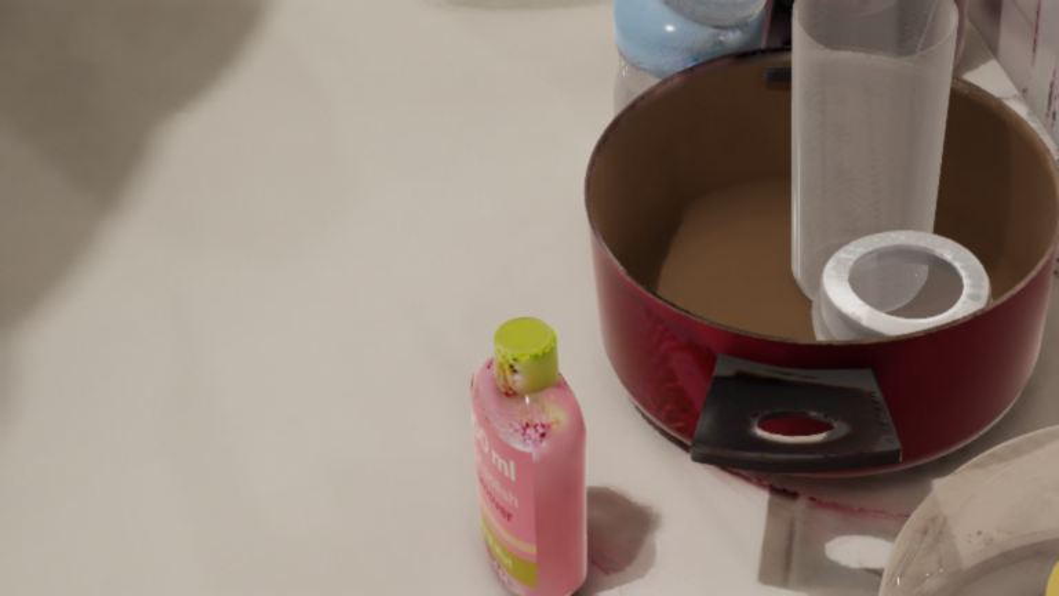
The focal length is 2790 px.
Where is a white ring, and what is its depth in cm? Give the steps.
Pixel: (850, 312)
Opposite edges: (821, 295), (983, 268)
Size in the image = sqrt((983 - 821)^2 + (295 - 268)^2) = 164 px
Physical size: about 6.1 cm
Depth = focal length * physical size / size in the image = 2790 * 6.1 / 164 = 103.8 cm
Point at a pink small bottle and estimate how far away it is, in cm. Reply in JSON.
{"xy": [530, 486], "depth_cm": 95.0}
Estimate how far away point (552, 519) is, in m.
0.962
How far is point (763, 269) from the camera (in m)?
1.126
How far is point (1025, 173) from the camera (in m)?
1.077
